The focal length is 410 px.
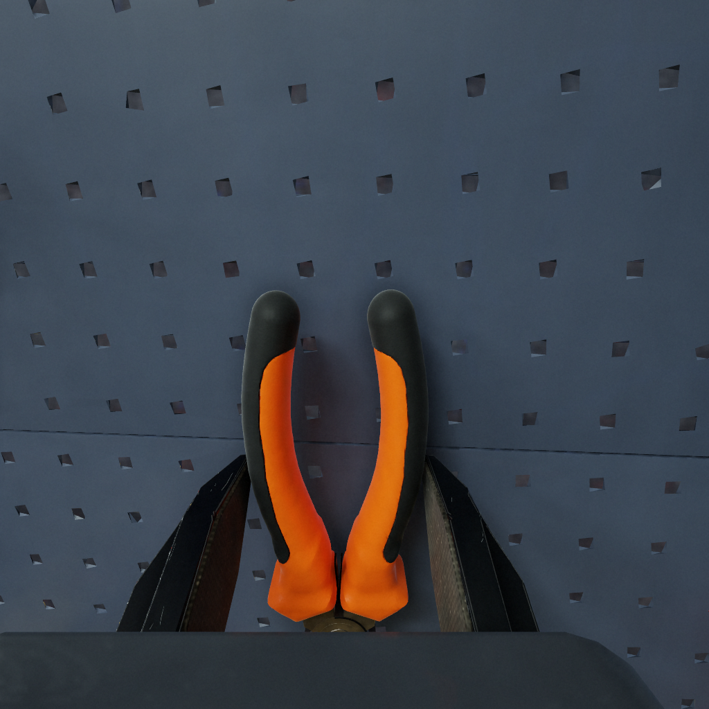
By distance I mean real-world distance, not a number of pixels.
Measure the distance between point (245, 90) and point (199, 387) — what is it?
0.09 meters

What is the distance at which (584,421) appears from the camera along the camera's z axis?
133 mm

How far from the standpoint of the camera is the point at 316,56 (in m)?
0.11

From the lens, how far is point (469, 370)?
0.13m

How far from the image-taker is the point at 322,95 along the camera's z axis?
114mm

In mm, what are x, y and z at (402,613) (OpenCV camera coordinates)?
(19, 102, 162)

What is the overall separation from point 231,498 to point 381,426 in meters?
0.04

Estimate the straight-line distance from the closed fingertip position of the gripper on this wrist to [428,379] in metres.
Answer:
0.04

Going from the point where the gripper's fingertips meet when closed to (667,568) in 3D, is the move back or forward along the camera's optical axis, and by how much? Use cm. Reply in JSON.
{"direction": "forward", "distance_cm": 1.8}

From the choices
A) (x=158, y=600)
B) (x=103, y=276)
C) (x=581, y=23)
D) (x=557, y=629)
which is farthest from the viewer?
(x=557, y=629)

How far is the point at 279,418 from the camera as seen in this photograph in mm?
111

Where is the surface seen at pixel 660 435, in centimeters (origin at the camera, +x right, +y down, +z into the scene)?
(9.8, 2.6, 13.2)

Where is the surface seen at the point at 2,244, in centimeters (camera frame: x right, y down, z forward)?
(-11.5, -3.6, 13.5)

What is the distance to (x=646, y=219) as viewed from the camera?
0.376 feet

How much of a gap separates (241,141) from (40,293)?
8.6 centimetres

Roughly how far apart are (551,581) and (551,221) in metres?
0.13

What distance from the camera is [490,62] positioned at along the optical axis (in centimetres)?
10.8

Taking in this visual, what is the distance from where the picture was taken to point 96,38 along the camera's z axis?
0.378 ft

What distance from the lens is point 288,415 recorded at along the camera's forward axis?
116mm

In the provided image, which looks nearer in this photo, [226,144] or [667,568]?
[226,144]

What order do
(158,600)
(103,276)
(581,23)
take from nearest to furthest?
(158,600), (581,23), (103,276)

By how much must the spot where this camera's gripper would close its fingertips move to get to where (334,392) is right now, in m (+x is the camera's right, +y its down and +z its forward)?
(-0.001, -0.019, 0.012)

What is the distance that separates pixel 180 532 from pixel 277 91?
0.12 m

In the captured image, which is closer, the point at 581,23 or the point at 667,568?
the point at 581,23

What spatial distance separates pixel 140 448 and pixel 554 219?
6.23 inches

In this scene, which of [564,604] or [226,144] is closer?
[226,144]

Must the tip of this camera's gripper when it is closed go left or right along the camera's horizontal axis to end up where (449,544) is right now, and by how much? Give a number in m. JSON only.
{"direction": "right", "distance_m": 0.026}
